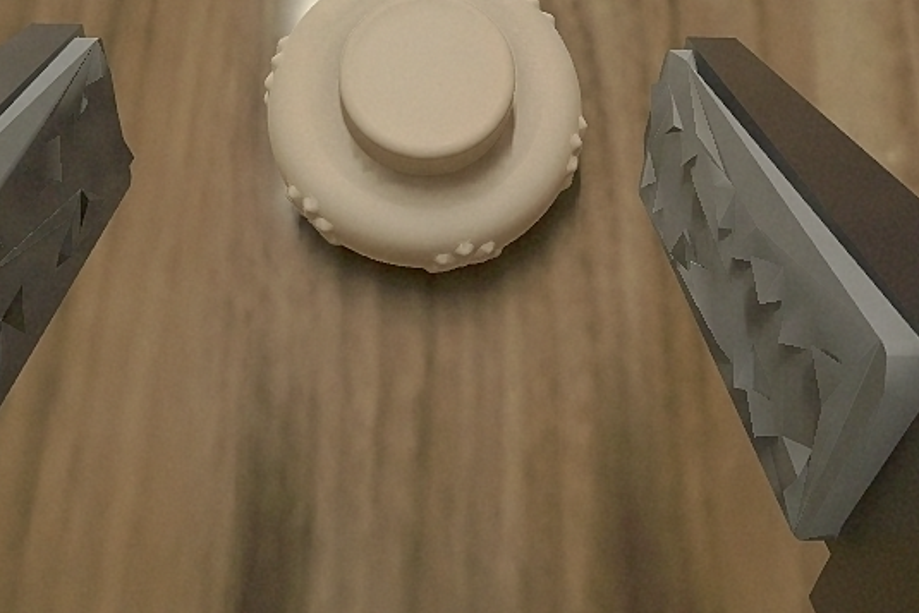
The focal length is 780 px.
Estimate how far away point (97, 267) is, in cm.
13.2
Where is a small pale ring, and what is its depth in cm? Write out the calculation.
Position in the image: (373, 151)
Edge pixels: (313, 224), (538, 0)
Span in the image = √((538 - 313)² + (224 - 0)²) = 317 px
True span ≈ 5.1 cm
Depth = focal length · true span / span in the image = 780 · 5.1 / 317 = 12.5 cm
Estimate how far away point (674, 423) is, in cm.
12.8
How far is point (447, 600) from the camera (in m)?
0.122
